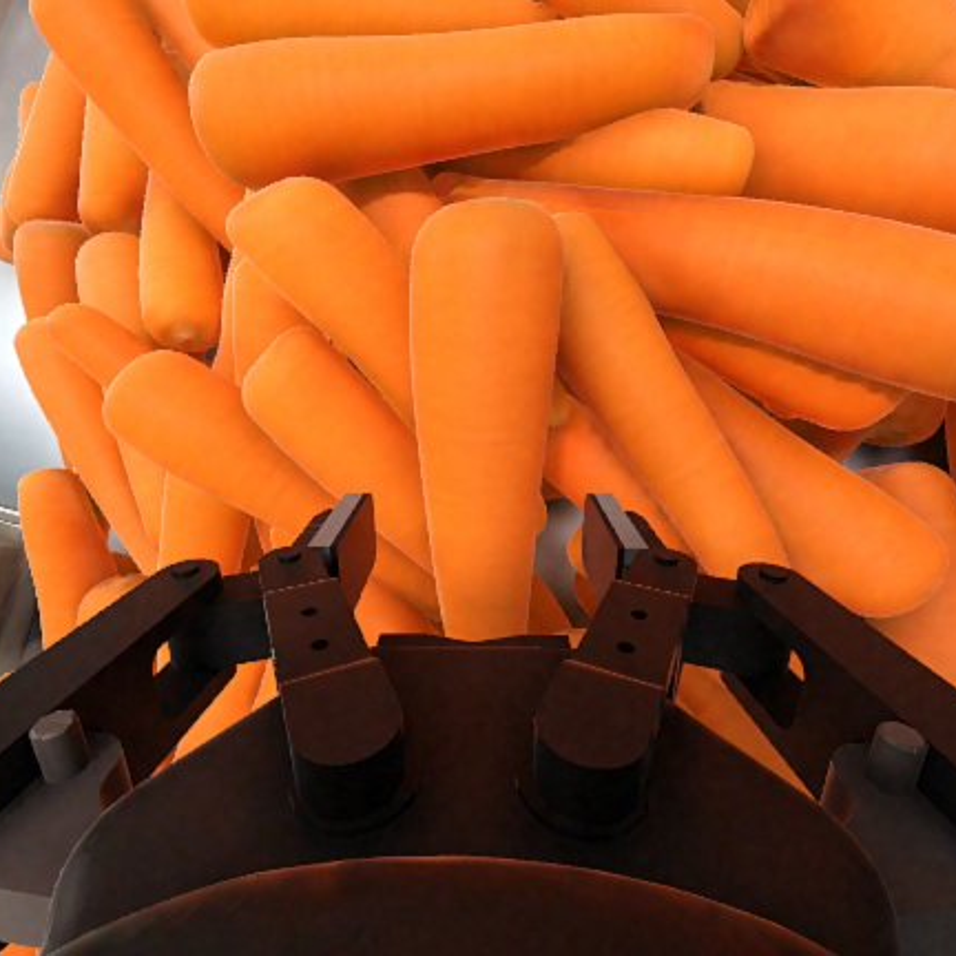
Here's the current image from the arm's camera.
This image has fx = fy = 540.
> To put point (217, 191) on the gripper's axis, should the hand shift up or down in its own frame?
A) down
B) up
B
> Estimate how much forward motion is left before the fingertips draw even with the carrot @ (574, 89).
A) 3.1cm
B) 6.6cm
B
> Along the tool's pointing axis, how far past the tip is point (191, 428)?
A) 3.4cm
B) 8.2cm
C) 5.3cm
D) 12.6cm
C
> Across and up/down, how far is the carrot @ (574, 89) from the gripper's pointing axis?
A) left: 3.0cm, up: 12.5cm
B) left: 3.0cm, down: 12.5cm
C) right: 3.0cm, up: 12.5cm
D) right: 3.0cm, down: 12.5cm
C
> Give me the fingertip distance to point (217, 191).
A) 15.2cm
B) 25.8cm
B
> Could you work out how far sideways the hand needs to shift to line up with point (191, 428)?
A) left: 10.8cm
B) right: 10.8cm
A
